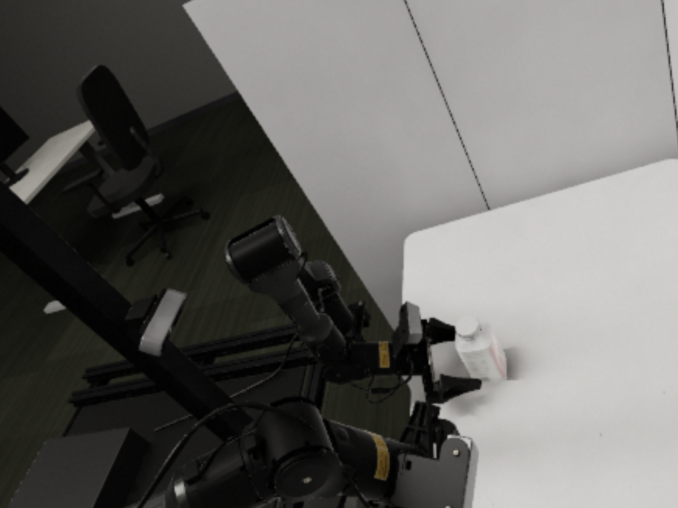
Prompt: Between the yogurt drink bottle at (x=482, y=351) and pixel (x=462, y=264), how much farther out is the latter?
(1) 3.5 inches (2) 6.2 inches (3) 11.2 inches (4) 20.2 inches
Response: (3)

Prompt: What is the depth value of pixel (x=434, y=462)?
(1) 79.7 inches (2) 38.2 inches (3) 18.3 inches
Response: (3)

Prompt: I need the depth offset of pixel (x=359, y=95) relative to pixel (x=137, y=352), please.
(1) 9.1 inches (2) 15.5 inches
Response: (2)

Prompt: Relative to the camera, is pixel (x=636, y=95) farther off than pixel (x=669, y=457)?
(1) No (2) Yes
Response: (2)

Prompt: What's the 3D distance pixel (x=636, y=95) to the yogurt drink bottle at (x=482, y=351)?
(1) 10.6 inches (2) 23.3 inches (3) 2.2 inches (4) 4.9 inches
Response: (2)

